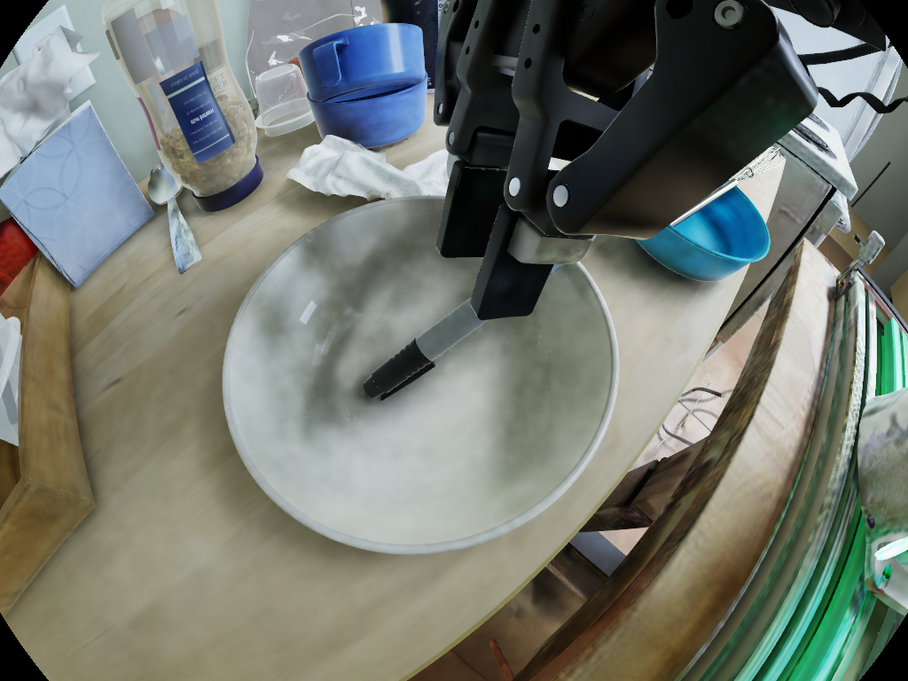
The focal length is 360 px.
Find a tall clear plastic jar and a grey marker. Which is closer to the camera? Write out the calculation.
Tall clear plastic jar: at (214, 143), depth ~ 19.0 cm
Grey marker: at (382, 380), depth ~ 14.6 cm
Depths: 14.6 < 19.0
Closer: grey marker
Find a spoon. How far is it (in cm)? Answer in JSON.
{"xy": [186, 259], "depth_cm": 21.4}
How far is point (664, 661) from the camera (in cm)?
12.6
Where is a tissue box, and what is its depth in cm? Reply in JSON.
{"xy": [65, 221], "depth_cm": 17.2}
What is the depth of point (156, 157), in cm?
30.0
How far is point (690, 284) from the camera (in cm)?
20.0
